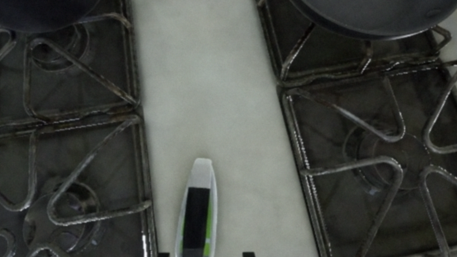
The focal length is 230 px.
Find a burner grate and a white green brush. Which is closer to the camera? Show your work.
Burner grate: at (135, 102), depth ≈ 28.2 cm
White green brush: at (198, 230), depth ≈ 19.9 cm
Comparison: 19.9 < 28.2
Answer: white green brush
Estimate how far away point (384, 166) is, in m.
0.26
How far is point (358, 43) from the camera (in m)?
0.33
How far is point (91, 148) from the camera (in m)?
0.30
